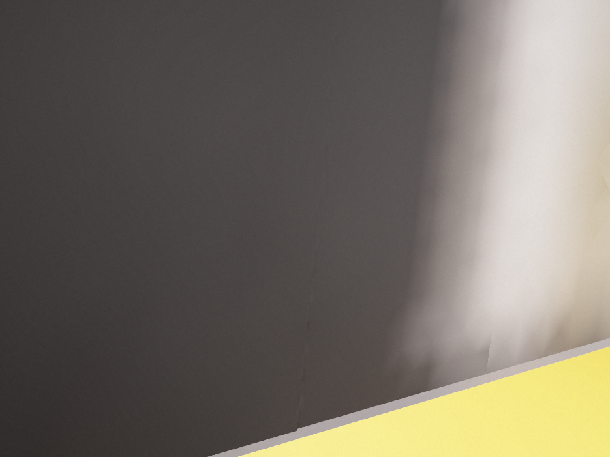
From the viewpoint of this photo, the point at 503,322 is 553 cm away.
The range from the camera to the point at 323,25 is 452 cm.
The camera is separated from the point at 1,348 by 408 cm.
The depth of the point at 115,165 is 416 cm.
Looking at the point at 308,192 and the point at 496,317, the camera sits closer to the point at 308,192.
From the lens, the point at 323,315 is about 488 cm away.
